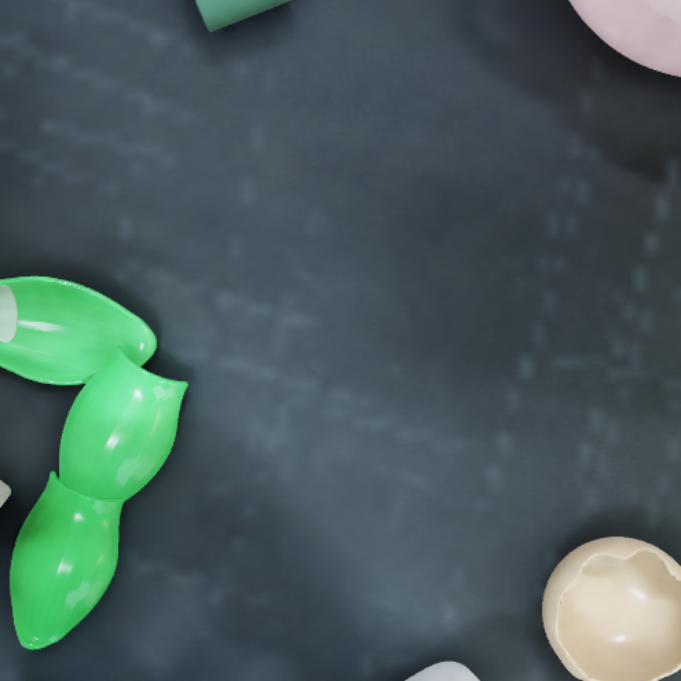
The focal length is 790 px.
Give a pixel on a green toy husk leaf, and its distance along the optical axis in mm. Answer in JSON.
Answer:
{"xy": [51, 590], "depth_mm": 247}

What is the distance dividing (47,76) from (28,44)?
11 millimetres

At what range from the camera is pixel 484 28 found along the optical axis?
0.849ft

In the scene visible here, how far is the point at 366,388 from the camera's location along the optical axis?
25.5 cm

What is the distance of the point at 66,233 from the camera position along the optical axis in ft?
0.861

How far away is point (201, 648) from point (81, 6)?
208 mm

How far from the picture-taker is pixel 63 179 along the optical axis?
0.263 meters

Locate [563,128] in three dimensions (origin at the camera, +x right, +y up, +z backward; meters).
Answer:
(0.070, 0.065, -0.256)

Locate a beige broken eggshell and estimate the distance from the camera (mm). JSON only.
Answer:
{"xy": [644, 612], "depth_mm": 243}

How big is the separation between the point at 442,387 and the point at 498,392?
1.8 centimetres

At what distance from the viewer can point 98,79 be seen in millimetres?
264

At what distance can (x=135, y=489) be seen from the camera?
0.833 feet

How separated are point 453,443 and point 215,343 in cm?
8.3

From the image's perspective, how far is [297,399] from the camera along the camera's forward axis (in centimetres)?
25.6

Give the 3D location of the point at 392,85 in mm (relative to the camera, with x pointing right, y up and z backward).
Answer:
(17, 78, -259)

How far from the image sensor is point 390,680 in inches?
9.83
